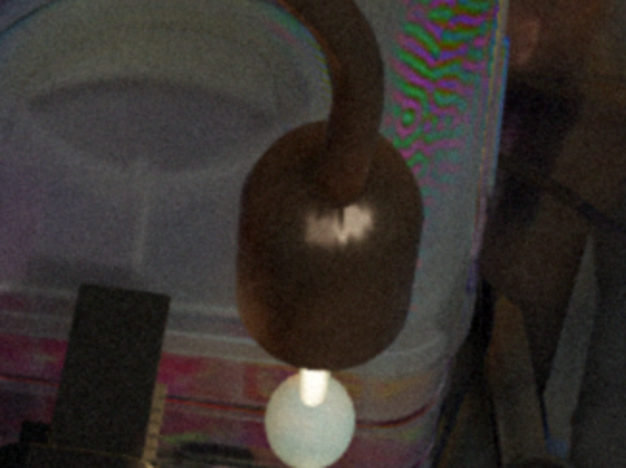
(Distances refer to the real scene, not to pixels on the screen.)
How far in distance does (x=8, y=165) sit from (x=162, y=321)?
0.071 m

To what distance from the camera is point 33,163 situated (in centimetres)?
89.9

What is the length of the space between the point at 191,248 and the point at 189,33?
66 mm

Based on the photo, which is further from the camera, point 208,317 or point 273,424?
point 208,317

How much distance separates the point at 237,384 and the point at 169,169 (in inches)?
2.50

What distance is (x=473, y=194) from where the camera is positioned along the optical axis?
90.2 cm

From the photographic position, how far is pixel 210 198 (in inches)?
35.31

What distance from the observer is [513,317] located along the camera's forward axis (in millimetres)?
1028

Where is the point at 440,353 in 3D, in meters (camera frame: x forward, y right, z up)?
(0.893, 0.034, -0.032)

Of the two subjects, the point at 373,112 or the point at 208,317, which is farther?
the point at 208,317

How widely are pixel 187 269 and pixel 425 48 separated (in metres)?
0.094

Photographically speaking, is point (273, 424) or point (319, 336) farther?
point (273, 424)

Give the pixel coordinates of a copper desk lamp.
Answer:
[350,234]

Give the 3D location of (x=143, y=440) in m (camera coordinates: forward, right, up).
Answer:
(0.836, -0.042, -0.051)

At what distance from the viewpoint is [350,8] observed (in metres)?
0.621

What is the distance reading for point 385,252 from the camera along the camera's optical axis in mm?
679

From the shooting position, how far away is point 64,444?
0.833m

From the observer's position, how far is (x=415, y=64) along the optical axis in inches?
36.18
